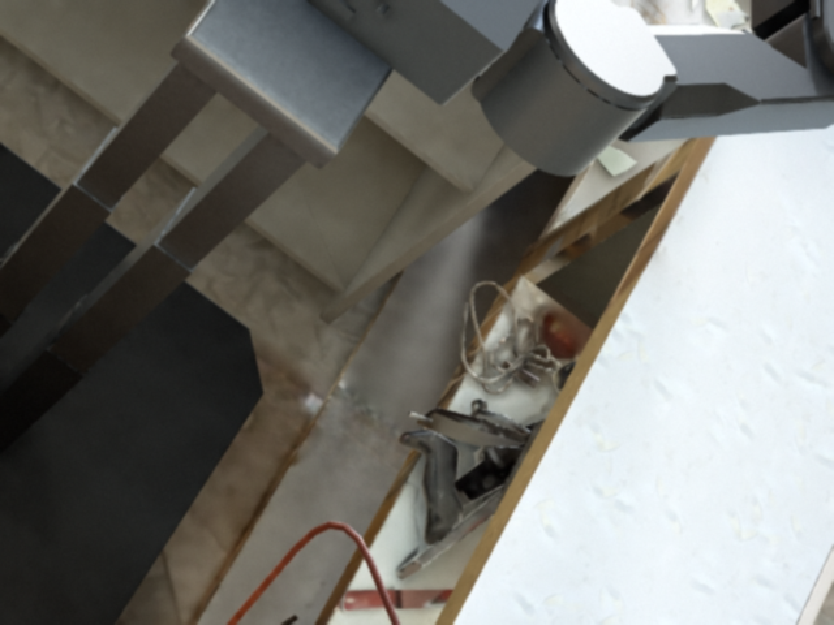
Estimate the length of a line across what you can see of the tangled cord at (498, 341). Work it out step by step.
Actual span: about 10.5 cm
Edge pixels: (470, 295), (518, 374)
Apparent span = sqrt((518 - 470)^2 + (374 - 295)^2) = 92 px
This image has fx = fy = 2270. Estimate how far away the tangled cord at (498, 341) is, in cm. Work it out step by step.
Distance from the camera = focal length * actual span / apparent span = 2270 * 10.5 / 92 = 259.1 cm
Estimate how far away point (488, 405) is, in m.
2.558
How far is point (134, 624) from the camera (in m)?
3.022
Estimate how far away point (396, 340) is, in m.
3.253
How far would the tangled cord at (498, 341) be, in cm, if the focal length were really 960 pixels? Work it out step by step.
Distance from the camera = focal length * actual span / apparent span = 960 * 10.5 / 92 = 109.6 cm
